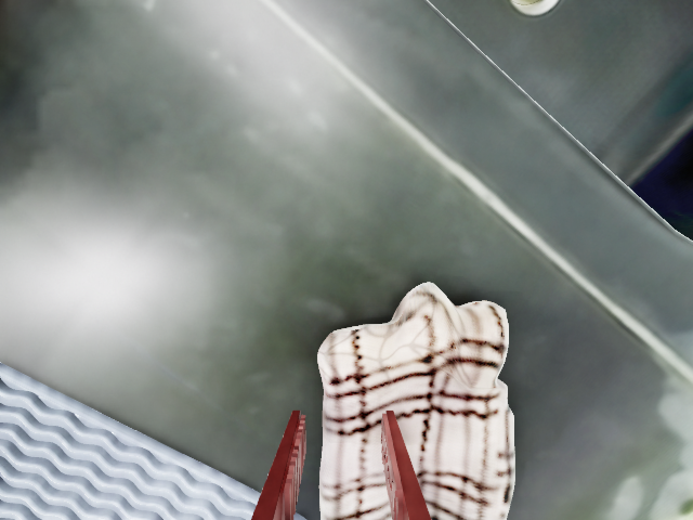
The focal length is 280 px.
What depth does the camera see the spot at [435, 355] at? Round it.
I'd estimate 14 cm.
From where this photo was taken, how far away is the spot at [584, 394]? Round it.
Close to 17 cm.
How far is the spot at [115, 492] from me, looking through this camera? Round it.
About 18 cm from the camera.
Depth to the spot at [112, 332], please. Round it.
The depth is 17 cm.
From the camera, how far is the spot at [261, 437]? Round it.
Estimated at 17 cm.
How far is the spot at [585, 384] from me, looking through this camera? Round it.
I'd say 17 cm.
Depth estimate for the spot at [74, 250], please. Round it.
16 cm, roughly.
